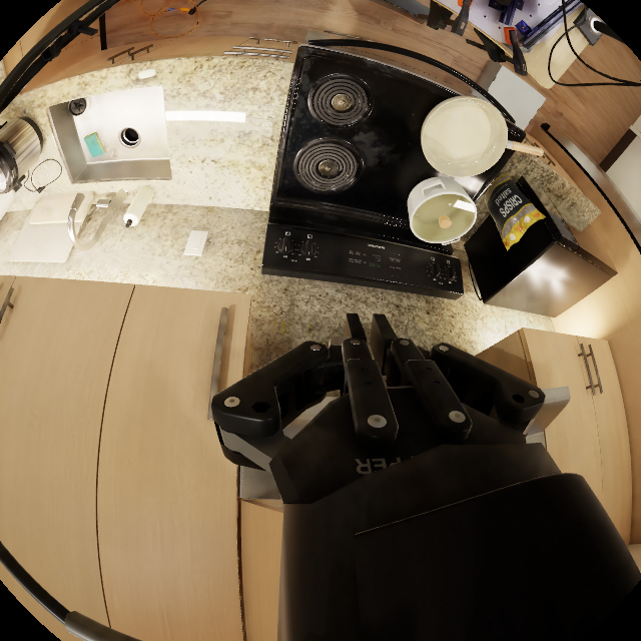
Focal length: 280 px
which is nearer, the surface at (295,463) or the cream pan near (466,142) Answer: The surface at (295,463).
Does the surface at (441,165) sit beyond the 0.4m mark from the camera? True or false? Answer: True.
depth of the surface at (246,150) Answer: ~0.820m.
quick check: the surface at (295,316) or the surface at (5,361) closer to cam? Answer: The surface at (5,361).
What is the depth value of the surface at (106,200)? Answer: ~0.839m.
